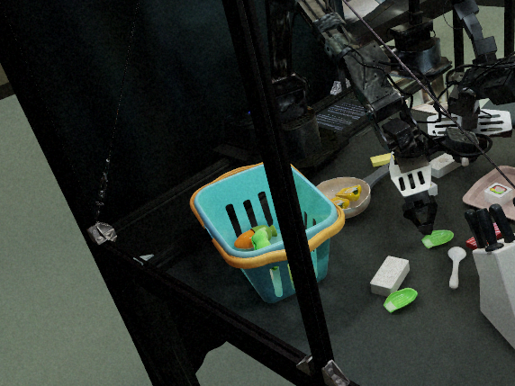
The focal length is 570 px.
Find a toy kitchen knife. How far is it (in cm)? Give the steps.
Position in the image: (501, 222)
Endpoints: (492, 204), (511, 242)
Size in the image = √((511 − 492)² + (242 − 204)²) = 42 px
Physical size ≈ 5.6 cm
Depth = focal length × physical size / size in the image = 570 × 5.6 / 42 = 76.0 cm
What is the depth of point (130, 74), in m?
1.096
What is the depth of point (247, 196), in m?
1.034
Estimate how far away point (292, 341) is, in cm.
84.0
